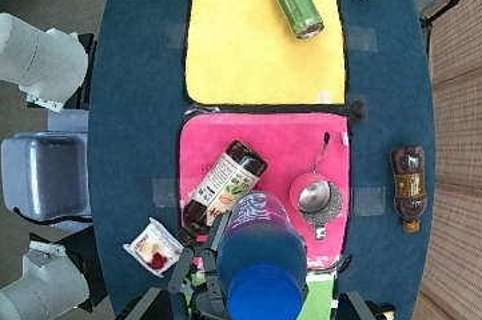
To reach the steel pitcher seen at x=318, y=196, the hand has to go right.
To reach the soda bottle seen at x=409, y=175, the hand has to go right.
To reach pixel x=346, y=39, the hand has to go right.
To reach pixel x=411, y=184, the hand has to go right.
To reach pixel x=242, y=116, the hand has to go left.
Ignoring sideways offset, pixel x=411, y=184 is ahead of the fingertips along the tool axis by 26 cm.
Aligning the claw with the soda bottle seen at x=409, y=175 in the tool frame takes 24 cm to the right and 2 cm up.
